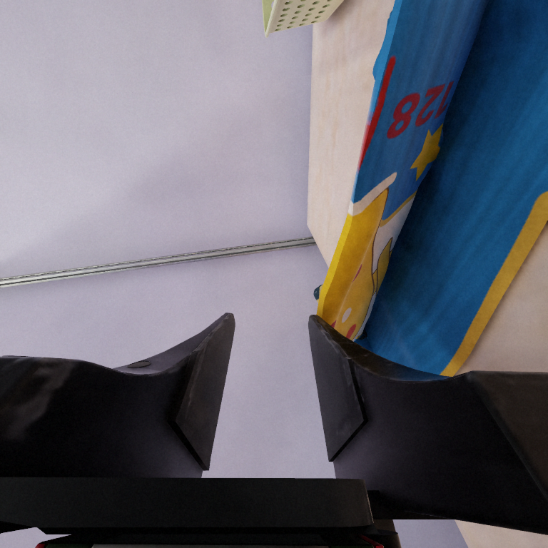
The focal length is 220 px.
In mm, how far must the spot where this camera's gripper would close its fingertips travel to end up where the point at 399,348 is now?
147

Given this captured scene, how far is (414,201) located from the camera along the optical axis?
162 millimetres

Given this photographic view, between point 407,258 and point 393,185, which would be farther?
point 407,258

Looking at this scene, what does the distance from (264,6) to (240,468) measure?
558mm

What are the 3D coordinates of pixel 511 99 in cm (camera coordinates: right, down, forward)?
(10.4, -7.6, 9.5)

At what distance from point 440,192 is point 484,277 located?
5.8 centimetres

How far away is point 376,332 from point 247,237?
42.4cm

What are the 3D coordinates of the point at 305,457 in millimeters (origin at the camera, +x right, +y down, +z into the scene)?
(38, 221, 262)

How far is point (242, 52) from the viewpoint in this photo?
36.8 cm

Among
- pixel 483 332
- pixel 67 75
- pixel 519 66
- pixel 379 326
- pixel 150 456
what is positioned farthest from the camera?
pixel 67 75

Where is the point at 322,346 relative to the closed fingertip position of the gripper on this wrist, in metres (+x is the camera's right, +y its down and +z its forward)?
(0.025, 0.011, -0.030)

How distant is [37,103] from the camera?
0.379 m

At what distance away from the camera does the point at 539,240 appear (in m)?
0.096

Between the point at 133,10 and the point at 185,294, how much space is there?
0.475 m

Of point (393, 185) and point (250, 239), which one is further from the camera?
point (250, 239)

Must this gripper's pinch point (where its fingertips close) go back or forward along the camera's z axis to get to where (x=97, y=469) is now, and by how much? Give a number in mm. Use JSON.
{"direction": "back", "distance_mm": 99}

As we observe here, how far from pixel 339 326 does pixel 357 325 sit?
60mm

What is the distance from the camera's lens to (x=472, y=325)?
5.08 inches

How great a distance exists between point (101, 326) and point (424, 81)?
1.893ft

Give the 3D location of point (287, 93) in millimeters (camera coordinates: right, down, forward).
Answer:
(25, -339, 409)

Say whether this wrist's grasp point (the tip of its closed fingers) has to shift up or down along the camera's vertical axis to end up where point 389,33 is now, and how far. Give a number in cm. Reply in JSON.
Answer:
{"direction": "up", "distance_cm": 9.9}

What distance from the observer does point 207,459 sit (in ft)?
0.307

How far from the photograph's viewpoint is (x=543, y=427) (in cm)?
2.6

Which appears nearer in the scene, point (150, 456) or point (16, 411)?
point (16, 411)

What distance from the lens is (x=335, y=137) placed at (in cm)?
29.9

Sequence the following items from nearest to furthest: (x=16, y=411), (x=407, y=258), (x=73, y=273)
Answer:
(x=16, y=411) → (x=407, y=258) → (x=73, y=273)

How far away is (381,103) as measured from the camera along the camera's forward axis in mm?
76
